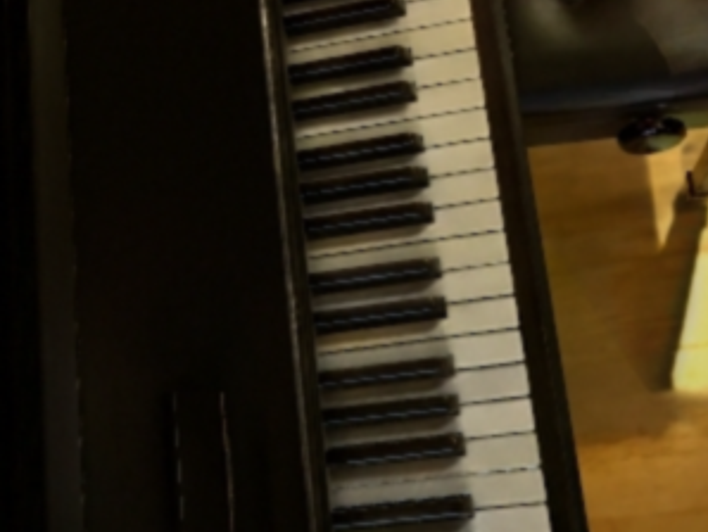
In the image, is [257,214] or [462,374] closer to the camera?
[257,214]

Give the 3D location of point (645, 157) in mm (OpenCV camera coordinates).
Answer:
(430, -160, 1482)

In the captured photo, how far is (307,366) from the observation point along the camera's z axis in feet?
2.221

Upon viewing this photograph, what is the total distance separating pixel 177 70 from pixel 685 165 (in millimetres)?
1034

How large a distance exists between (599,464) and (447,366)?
30.86 inches

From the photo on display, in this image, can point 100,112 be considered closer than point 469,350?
Yes

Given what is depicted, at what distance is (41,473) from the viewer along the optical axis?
463mm

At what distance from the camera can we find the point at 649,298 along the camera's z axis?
4.693ft

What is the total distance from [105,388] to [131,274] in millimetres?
70

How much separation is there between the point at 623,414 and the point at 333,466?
2.698 ft

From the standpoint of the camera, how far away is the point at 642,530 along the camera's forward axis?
4.441ft

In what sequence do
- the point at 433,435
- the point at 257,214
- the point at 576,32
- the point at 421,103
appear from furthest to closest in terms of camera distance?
the point at 576,32 > the point at 421,103 > the point at 433,435 > the point at 257,214

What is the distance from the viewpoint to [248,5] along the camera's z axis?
68.2cm

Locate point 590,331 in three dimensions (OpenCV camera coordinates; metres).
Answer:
(0.338, 0.094, 1.428)

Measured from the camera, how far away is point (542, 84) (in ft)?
3.313

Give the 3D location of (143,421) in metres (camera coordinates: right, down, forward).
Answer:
(-0.118, 0.087, 0.550)

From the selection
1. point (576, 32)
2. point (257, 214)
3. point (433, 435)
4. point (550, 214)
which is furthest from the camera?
point (550, 214)

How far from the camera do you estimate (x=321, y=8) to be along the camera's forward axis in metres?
0.766

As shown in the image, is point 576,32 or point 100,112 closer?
point 100,112

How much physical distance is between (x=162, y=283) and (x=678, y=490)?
1003 millimetres

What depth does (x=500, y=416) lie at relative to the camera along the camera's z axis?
671 mm

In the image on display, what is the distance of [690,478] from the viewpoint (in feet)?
4.475

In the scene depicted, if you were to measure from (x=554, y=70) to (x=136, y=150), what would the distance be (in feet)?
1.789
